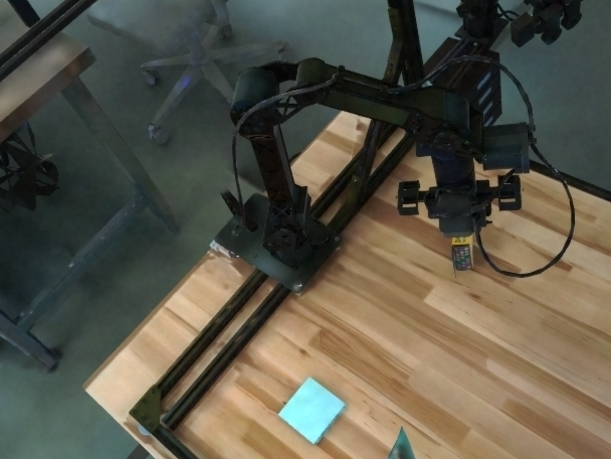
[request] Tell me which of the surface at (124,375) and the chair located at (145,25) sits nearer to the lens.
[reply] surface at (124,375)
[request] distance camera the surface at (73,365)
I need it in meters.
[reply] 2.22
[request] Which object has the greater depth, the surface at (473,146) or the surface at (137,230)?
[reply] surface at (137,230)
